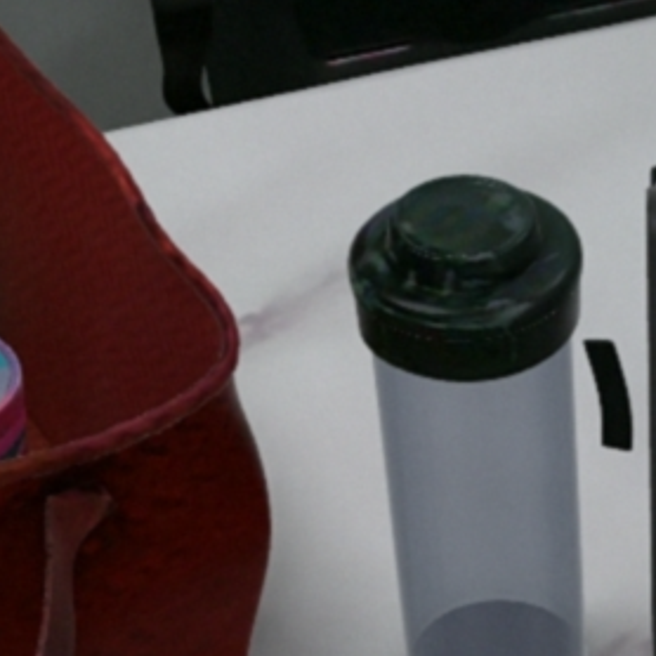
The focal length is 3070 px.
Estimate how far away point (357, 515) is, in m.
1.219
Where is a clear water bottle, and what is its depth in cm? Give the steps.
Pixel: (468, 534)
Edges: (394, 543), (580, 528)
Apparent span = √((580 - 394)² + (543 - 528)²) = 187 px
True span ≈ 6.6 cm
Depth = focal length × true span / apparent span = 3070 × 6.6 / 187 = 108.4 cm
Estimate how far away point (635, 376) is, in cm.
127.5
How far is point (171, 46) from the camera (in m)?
1.745
